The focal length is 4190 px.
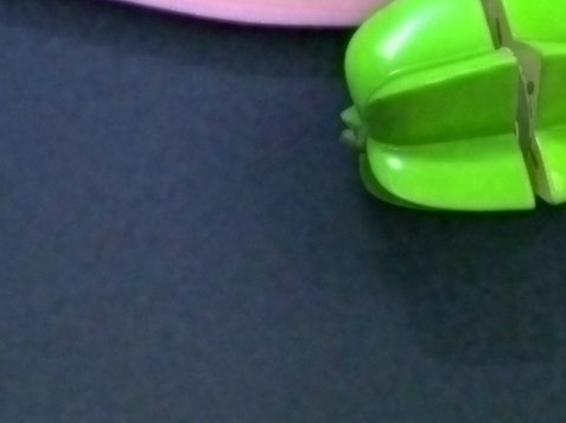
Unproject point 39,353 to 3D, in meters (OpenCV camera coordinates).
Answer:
(-0.049, 0.028, 0.839)

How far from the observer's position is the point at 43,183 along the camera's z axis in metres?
0.850

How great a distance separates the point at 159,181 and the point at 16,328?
42 millimetres

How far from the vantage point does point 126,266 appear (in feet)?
2.770

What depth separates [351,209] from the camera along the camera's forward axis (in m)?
0.847

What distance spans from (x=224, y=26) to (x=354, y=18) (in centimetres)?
2.9

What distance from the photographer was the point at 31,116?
33.67 inches

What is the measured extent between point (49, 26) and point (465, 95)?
10.0cm

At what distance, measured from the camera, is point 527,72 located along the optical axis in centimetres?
81.7

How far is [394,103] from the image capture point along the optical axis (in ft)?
2.653

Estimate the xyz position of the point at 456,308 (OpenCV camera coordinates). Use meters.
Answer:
(0.035, 0.019, 0.840)

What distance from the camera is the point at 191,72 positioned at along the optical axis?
33.77 inches

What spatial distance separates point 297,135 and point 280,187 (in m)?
0.012

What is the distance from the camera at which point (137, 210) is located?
2.783 feet

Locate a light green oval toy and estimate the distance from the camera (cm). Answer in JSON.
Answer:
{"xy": [437, 74], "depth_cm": 80.7}
